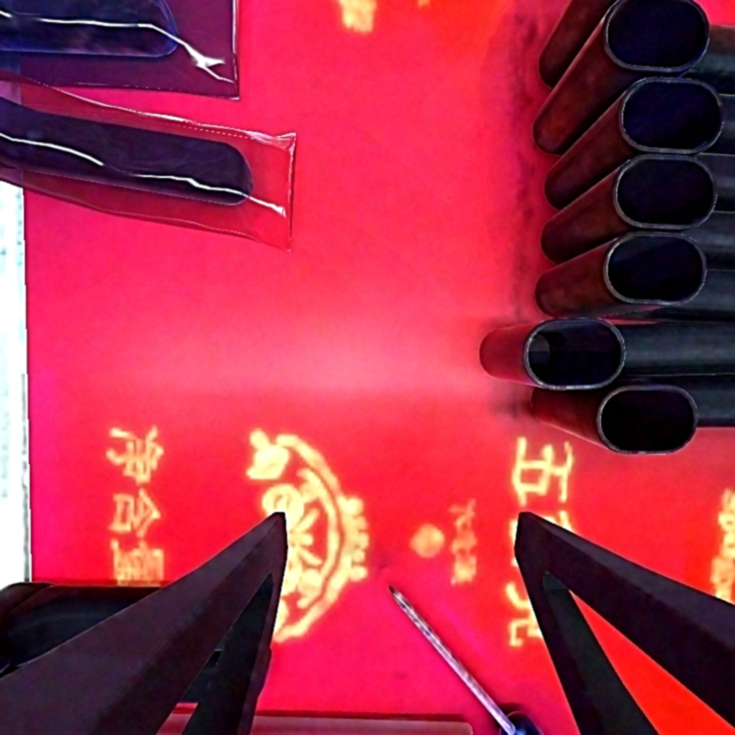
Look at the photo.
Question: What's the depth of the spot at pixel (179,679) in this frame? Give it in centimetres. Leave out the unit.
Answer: 4

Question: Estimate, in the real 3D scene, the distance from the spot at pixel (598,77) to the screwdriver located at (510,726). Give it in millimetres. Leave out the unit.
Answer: 266

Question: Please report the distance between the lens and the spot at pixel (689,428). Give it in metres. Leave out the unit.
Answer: 0.11

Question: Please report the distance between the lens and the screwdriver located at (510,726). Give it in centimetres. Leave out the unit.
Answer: 15

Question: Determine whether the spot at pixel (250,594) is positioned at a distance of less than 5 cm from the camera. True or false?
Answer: false

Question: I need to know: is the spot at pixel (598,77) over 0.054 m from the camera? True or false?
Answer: true

